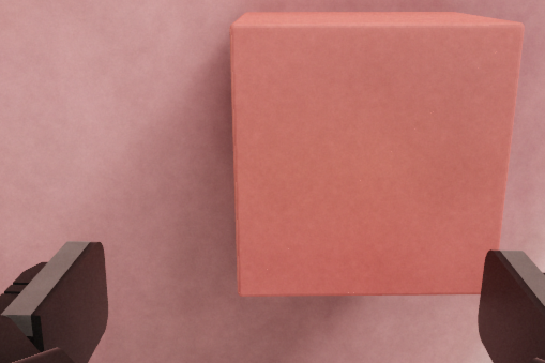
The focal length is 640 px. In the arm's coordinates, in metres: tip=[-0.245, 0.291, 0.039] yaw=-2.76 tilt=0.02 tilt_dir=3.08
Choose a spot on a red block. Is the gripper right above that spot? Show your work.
Red block: at (348, 198)
Where the gripper would land: (292, 238)
Error right in the picture ≈ 0.014 m
Error up in the picture ≈ 0.011 m
Picture right, in the arm's axes = (cos(yaw), sin(yaw)) = (cos(-2.76), sin(-2.76)) = (-0.928, -0.372)
Picture up, in the arm's axes = (-sin(yaw), cos(yaw)) = (0.372, -0.928)
Move = error right × picture right + error up × picture up = 0.014 × (-0.928, -0.372) + 0.011 × (0.372, -0.928) = (-0.009, -0.015) m
Target = tip + move = (-0.245, 0.291) + (-0.009, -0.015) = (-0.254, 0.276) m
Length of the move = √((-0.009)² + (-0.015)²) = 0.017 m
Lined up (within 0.02 m)? 0.017 < 0.02, so yes
